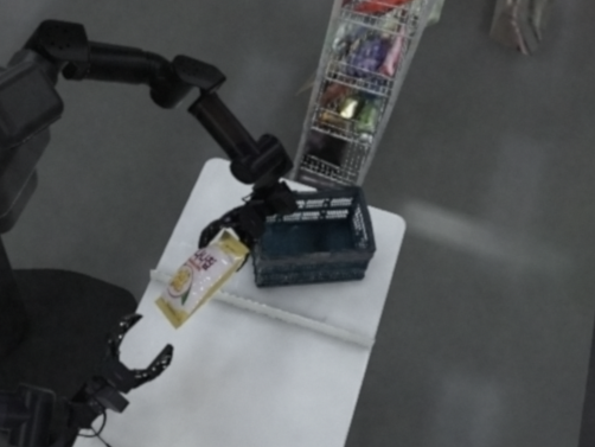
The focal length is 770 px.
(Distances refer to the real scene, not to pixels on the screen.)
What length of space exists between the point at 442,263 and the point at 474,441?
71.1 centimetres

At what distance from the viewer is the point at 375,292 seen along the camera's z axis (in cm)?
206.5

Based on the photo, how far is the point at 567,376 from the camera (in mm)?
2837

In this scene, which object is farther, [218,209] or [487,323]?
[487,323]

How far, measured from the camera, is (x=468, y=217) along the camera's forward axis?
3.166m

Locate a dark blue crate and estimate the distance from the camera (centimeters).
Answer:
(290, 247), 210.1 centimeters

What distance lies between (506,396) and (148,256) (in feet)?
4.651

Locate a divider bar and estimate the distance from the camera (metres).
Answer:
[364, 342], 1.959 metres

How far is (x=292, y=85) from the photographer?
342.6 cm

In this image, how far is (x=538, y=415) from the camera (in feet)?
8.988

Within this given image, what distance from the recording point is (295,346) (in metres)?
1.949

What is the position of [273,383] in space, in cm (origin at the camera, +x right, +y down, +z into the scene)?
(-6.0, 39.8, 188.8)

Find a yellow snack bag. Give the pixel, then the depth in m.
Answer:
(197, 283), 1.609 m

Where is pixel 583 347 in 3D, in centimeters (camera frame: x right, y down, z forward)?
(108.6, 47.3, 291.0)

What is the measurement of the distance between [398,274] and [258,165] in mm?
1328

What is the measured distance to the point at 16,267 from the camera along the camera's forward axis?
2790 millimetres

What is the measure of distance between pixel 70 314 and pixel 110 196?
0.692 metres

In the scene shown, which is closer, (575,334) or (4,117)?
(4,117)

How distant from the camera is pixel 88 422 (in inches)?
59.29
